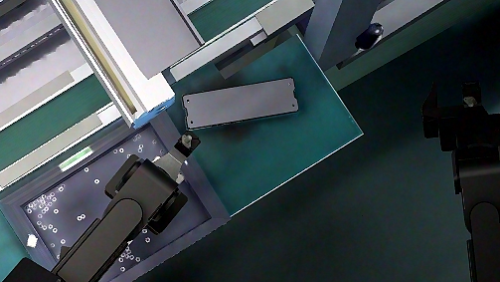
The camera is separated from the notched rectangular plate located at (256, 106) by 4.38 meters.
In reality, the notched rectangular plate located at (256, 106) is 0.05 meters wide.
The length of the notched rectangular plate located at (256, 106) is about 0.16 meters.
